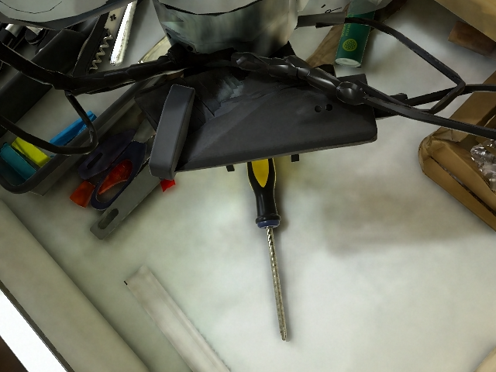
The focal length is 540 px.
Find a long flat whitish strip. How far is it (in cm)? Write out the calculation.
Pixel: (187, 336)
Edge pixels: (165, 335), (187, 317)
Size in pixels = √((187 − 165)² + (335 − 317)²) = 28 px
Physical size ≈ 2.6 cm
Depth = focal length × physical size ÷ size in pixels = 540 × 2.6 ÷ 28 = 50.1 cm
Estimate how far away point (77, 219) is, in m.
0.552
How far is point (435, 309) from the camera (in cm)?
48.1
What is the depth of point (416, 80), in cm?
54.4
